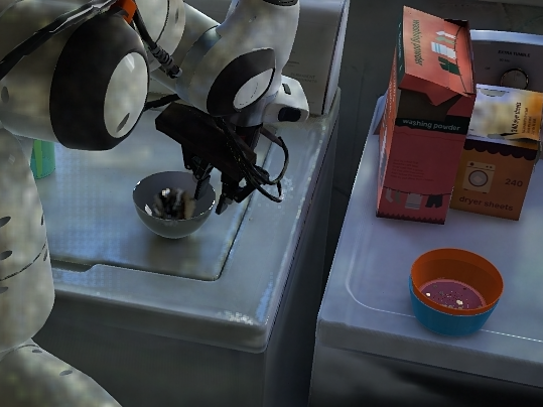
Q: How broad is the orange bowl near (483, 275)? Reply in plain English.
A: A grasp on the orange bowl near (483, 275) requires a jaw opening of about 0.12 metres.
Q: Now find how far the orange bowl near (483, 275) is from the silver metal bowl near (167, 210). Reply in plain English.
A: Taking depth into account, the silver metal bowl near (167, 210) and the orange bowl near (483, 275) are 0.47 metres apart.
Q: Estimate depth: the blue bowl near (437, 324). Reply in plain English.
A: Seen from the camera, the blue bowl near (437, 324) lies at a depth of 1.29 metres.
